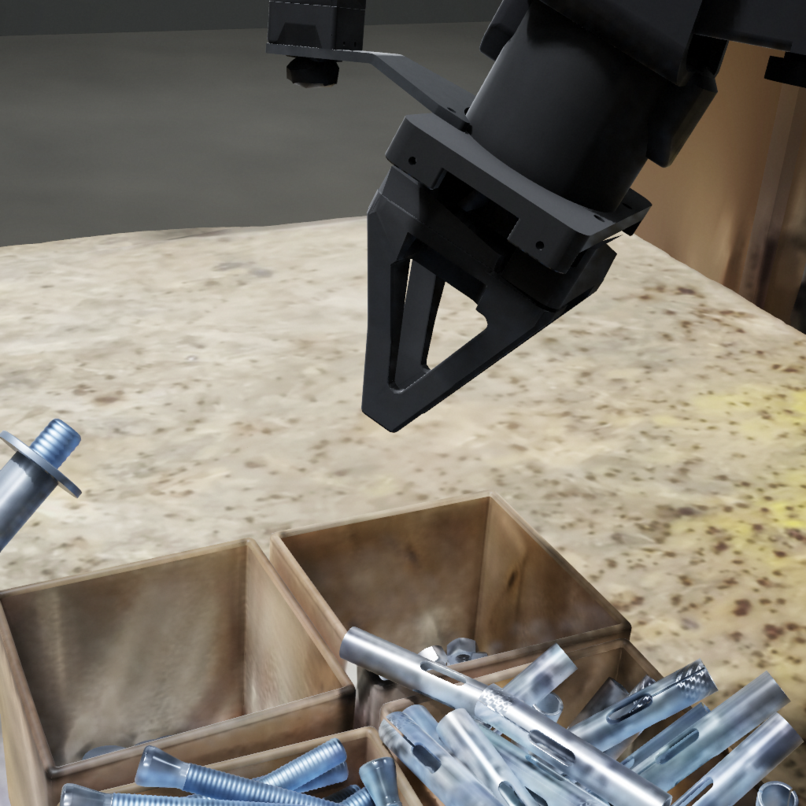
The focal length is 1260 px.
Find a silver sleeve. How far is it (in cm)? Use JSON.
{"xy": [457, 696], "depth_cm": 44.2}
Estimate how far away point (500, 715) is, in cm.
42.3
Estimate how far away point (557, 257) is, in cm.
35.6
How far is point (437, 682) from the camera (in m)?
0.45
